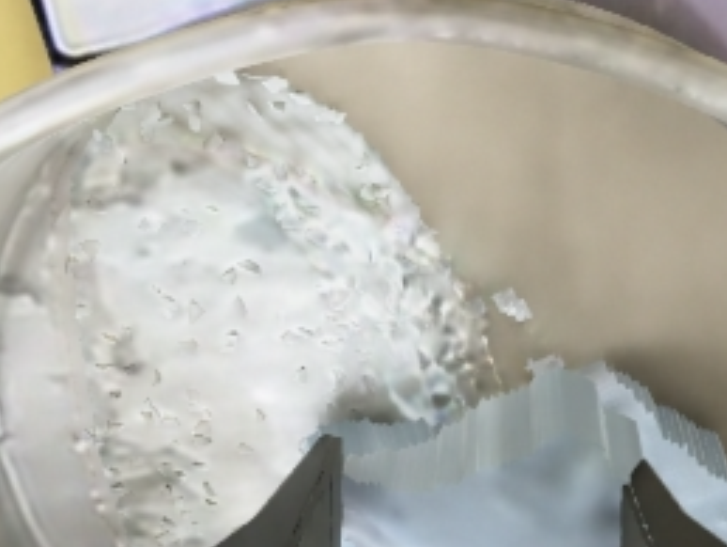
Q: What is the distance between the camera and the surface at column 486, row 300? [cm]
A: 23
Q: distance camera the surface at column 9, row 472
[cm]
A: 26
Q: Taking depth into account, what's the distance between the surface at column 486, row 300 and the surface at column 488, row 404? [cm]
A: 6
